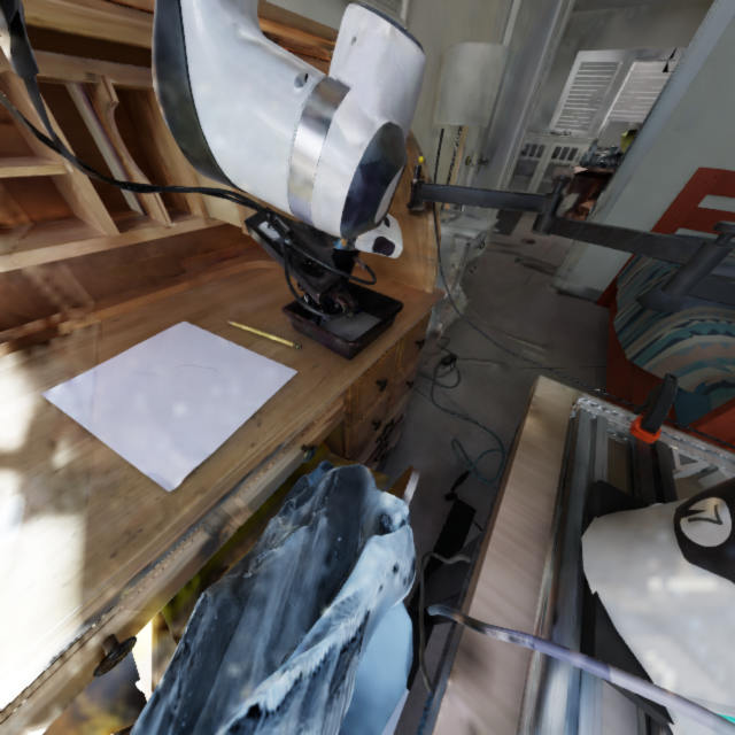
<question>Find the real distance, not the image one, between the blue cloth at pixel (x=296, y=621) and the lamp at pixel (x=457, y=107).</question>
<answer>roughly 167.4 cm</answer>
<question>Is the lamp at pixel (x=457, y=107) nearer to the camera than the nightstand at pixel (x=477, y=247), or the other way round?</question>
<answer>the lamp</answer>
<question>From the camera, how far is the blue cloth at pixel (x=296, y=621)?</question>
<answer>roughly 23.1 cm</answer>
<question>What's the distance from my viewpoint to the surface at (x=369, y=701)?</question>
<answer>roughly 26.3 cm</answer>
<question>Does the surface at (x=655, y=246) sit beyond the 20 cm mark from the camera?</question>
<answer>yes</answer>
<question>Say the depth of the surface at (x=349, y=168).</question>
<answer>roughly 17.4 cm</answer>
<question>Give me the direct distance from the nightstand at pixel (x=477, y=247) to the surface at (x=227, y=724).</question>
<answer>roughly 174.5 cm</answer>
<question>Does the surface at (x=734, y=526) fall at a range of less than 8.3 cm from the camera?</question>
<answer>no</answer>
